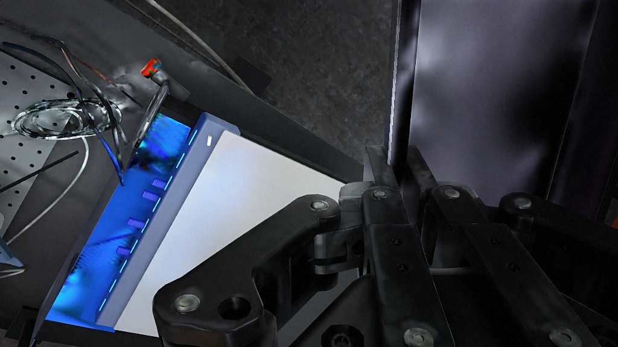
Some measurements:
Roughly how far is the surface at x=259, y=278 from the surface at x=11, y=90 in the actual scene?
~65.3cm.

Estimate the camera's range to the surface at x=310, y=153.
~81.6cm.

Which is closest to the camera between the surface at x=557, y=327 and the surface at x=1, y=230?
The surface at x=557, y=327.

